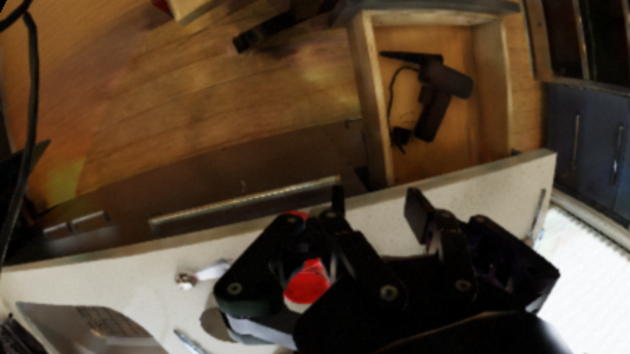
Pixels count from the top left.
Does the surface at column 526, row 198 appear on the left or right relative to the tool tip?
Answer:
Right, that's it.
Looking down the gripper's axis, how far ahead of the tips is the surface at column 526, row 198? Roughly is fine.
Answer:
Roughly 18 cm ahead of the tips.
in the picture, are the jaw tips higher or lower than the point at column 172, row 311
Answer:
The jaw tips are higher in the picture.
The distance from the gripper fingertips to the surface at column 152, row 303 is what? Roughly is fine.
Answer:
It measures 42 cm.
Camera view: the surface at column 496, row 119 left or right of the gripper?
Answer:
For the surface at column 496, row 119, it's right.
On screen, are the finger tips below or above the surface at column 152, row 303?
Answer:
In the image, the finger tips are above the surface at column 152, row 303.
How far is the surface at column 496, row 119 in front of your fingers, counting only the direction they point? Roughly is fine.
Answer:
About 28 cm along the axis.
